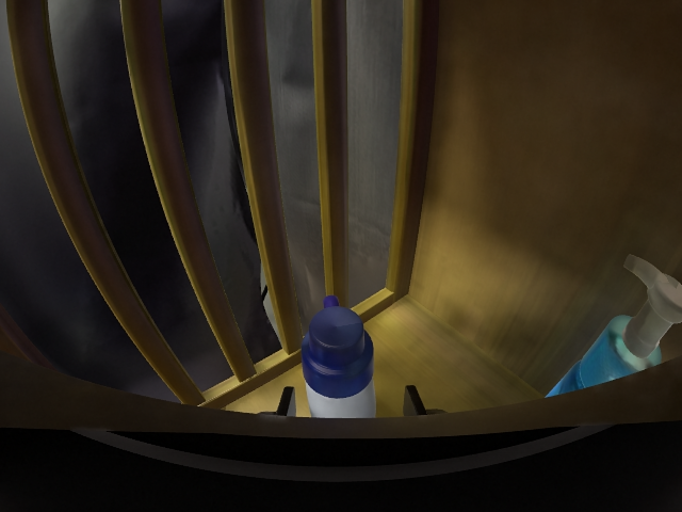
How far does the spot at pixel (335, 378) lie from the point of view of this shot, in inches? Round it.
5 in
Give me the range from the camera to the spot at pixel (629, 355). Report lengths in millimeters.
109 mm
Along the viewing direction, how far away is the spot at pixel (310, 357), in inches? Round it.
6 in
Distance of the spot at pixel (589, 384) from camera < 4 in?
No
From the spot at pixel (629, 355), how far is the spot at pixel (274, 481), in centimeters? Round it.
18 cm
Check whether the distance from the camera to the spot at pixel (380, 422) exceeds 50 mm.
No
